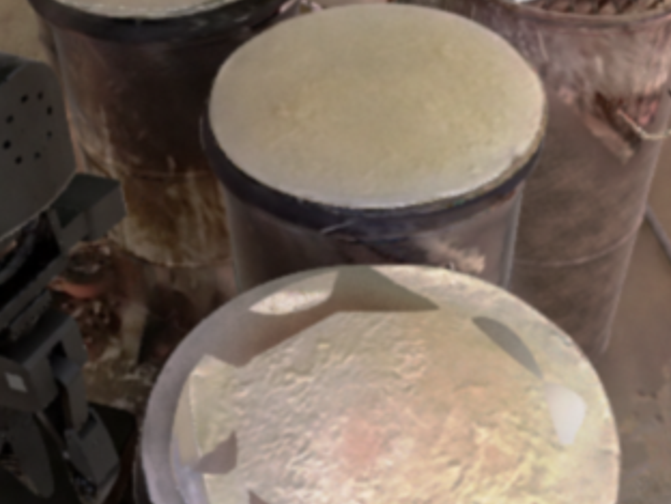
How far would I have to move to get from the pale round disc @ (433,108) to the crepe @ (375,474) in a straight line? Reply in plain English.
About 0.50 metres, straight-line.

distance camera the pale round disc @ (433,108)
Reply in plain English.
Maybe 1.34 metres.

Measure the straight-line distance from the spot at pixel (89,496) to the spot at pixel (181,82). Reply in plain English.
Straight line: 0.85 metres.

